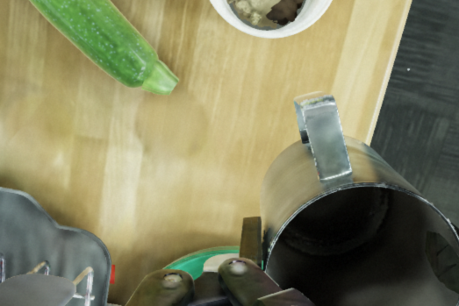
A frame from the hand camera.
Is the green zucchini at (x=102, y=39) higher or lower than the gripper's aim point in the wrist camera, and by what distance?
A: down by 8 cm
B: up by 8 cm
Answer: B
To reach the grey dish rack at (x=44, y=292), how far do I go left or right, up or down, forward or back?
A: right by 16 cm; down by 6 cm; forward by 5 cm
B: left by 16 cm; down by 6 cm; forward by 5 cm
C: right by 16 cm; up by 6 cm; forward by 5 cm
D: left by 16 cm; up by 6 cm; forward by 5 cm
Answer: B
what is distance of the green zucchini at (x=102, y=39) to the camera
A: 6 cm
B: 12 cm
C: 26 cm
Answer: C
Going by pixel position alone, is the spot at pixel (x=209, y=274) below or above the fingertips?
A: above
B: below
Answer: B
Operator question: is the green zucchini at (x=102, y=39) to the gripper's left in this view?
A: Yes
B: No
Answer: A
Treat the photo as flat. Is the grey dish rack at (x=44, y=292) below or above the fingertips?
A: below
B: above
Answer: A
